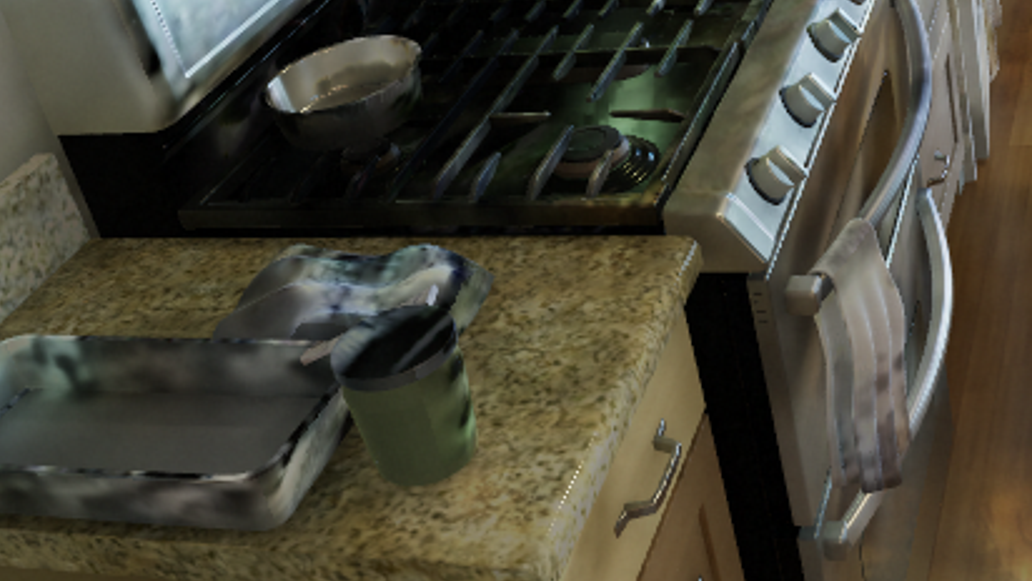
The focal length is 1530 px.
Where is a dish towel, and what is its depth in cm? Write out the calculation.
Position in the image: (875, 364)
Edges: (847, 223), (878, 490)
Apparent span = sqrt((878 - 847)**2 + (490 - 223)**2) = 269 px
True span ~ 26.6 cm
Distance from the camera = focal length * true span / apparent span = 1530 * 26.6 / 269 = 151.3 cm
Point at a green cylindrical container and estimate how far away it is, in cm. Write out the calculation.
Position in the image: (414, 381)
Edges: (383, 310), (433, 482)
Apparent span = sqrt((433 - 383)**2 + (482 - 310)**2) = 179 px
True span ~ 12.8 cm
Distance from the camera = focal length * true span / apparent span = 1530 * 12.8 / 179 = 109.4 cm
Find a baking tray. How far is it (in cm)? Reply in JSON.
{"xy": [131, 396], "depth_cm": 126.6}
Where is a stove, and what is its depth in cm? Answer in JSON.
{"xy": [582, 206], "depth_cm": 135.4}
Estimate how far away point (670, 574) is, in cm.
128.8
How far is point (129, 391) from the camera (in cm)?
127.3
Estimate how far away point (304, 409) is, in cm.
120.3
